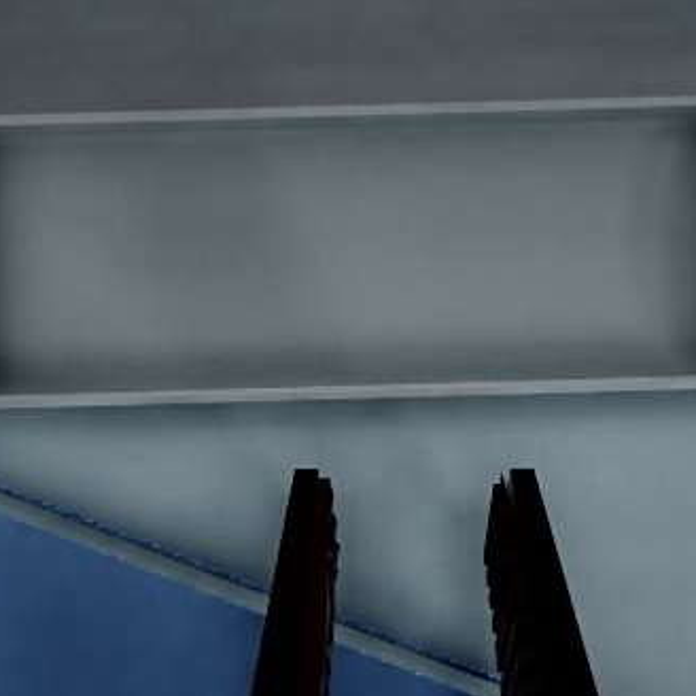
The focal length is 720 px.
the depth at the glasses case at pixel (x=245, y=143), in inches? 5.5
depth from camera for the spot at (x=206, y=544)
Answer in inches. 6.1
If I'm looking through this camera, how far away is the spot at (x=26, y=274), in inches? 5.8
